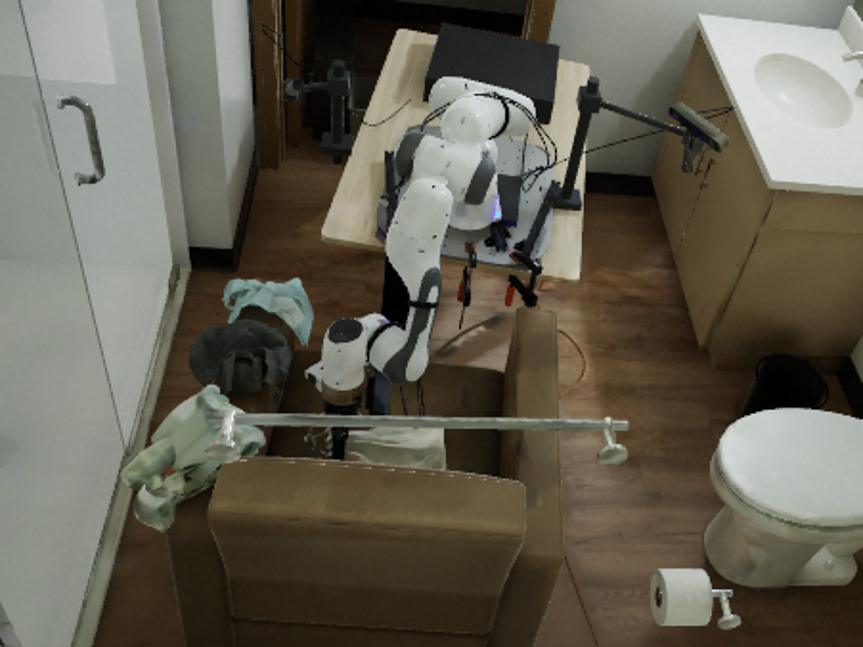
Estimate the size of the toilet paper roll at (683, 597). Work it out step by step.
Physical span ≈ 14.0 cm
Edges: (651, 597), (711, 597)
Span in pixels = 711 − 651 = 60 px
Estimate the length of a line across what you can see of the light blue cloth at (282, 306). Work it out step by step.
Physical span ≈ 21.0 cm
Edges: (226, 289), (313, 316)
Span in pixels = √((313 − 226)² + (316 − 289)²) = 91 px
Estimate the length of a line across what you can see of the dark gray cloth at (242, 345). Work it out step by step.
Physical span ≈ 16.1 cm
Edges: (231, 391), (249, 319)
Span in pixels = √((249 − 231)² + (391 − 319)²) = 74 px
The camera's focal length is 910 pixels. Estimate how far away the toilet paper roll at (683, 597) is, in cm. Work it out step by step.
Depth = focal length × physical span / span in pixels = 910 × 14.0 / 60 = 212.3 cm
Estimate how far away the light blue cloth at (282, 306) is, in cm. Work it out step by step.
Depth = focal length × physical span / span in pixels = 910 × 21.0 / 91 = 210.0 cm
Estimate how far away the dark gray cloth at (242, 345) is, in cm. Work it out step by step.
Depth = focal length × physical span / span in pixels = 910 × 16.1 / 74 = 198.0 cm
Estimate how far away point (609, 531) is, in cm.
269.0
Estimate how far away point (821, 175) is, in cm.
270.6
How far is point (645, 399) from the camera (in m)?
3.089
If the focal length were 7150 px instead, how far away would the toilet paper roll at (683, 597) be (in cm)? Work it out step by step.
Depth = focal length × physical span / span in pixels = 7150 × 14.0 / 60 = 1668.3 cm
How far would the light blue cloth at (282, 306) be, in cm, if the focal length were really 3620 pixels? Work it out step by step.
Depth = focal length × physical span / span in pixels = 3620 × 21.0 / 91 = 835.4 cm
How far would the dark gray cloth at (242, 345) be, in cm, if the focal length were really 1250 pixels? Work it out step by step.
Depth = focal length × physical span / span in pixels = 1250 × 16.1 / 74 = 272.0 cm
